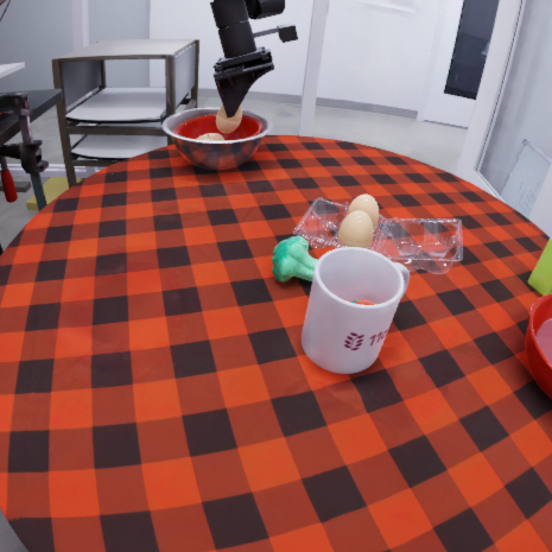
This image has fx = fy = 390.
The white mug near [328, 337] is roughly 0.077 m across.
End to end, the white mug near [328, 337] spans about 0.122 m.
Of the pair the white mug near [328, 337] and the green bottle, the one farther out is the green bottle.
